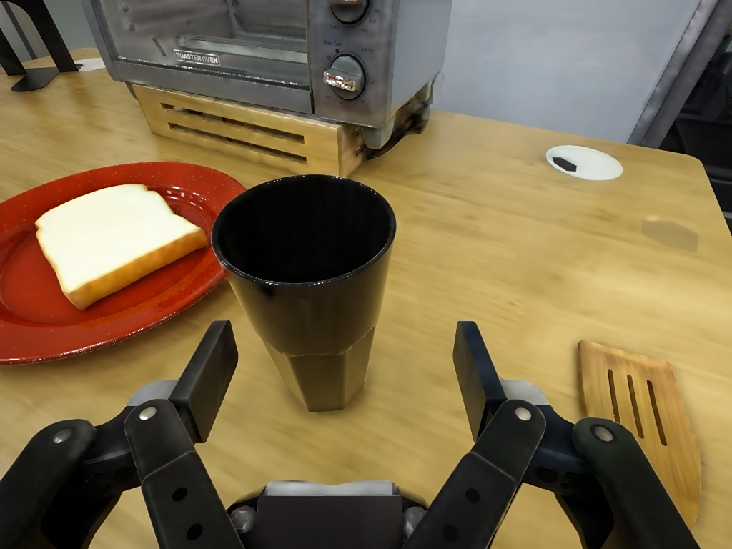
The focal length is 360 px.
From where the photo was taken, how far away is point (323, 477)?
20.0 cm

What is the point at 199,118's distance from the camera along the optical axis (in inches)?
17.71

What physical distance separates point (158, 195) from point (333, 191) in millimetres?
255

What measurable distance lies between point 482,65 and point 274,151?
47.9 centimetres

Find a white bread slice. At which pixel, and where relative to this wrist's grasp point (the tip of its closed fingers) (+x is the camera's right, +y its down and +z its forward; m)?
[110,257], offset (-0.197, -0.032, 0.136)

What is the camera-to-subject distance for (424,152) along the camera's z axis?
47.9 centimetres

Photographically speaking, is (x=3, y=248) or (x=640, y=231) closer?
(x=3, y=248)

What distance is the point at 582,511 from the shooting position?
9.5 cm

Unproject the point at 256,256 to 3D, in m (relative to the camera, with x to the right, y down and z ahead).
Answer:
(-0.057, -0.009, 0.185)

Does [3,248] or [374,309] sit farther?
[3,248]

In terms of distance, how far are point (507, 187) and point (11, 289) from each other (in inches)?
18.98

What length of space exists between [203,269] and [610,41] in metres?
0.731

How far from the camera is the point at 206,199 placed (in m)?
0.367

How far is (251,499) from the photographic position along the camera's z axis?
0.263 ft

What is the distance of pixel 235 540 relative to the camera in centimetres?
6.7

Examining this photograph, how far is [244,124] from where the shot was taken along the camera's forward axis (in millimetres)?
435

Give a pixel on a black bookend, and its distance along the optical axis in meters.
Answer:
(31, 6), 0.624 meters

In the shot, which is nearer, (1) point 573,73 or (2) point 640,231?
(2) point 640,231

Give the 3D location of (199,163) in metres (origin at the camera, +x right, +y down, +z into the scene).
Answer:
(-0.209, -0.139, 0.451)

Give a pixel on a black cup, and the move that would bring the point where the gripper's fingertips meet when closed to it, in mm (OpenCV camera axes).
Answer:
(312, 326), offset (-13, 2, -7)
